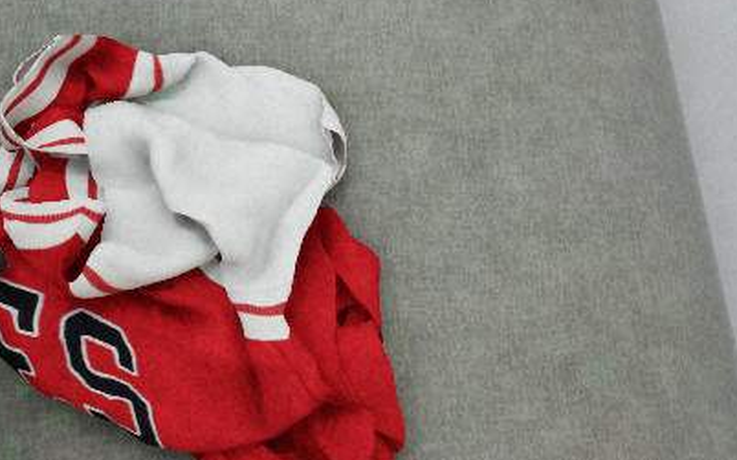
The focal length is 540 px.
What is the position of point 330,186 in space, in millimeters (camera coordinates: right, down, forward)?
(-21, -21, 267)

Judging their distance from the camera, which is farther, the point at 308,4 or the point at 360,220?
the point at 308,4

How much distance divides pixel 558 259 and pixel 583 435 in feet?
0.291

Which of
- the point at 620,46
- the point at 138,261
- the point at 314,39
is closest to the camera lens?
the point at 138,261

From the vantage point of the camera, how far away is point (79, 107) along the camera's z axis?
0.243 metres

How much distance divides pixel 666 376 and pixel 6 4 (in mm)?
398

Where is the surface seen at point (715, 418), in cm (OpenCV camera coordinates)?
(18.1, 10.5, 33.1)

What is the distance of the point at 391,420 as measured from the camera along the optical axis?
22.7cm

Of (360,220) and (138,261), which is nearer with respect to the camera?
(138,261)

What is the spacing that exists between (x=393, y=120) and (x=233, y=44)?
0.300 ft

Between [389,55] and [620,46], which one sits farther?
[620,46]

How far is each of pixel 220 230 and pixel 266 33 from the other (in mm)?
124

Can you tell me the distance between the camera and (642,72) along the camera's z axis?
0.391 meters

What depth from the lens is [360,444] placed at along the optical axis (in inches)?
8.58

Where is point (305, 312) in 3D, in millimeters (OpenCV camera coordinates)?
(-28, 35, 223)

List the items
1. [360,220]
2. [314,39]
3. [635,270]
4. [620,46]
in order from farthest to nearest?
[620,46]
[635,270]
[314,39]
[360,220]

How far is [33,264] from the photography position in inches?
7.47

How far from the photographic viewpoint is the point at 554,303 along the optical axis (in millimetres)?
300

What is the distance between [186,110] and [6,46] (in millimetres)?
104

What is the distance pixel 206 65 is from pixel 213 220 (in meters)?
0.094

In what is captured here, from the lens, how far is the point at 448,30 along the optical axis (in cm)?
32.8

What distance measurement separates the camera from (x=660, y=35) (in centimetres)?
43.3

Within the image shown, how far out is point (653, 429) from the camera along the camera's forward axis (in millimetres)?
302
